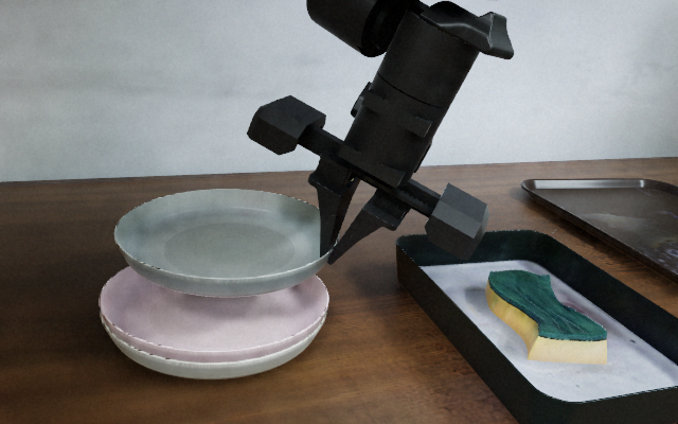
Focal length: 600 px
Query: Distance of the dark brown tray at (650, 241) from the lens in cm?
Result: Its depth is about 78.3 cm.
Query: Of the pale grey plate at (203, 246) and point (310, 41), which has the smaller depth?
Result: The pale grey plate at (203, 246), by the look of it.
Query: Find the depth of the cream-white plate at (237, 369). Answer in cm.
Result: Looks like 42.7 cm.
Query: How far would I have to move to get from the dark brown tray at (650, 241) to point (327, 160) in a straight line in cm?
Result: About 54.6 cm, straight-line.
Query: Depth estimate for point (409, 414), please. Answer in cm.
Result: Somewhere near 42.4 cm.
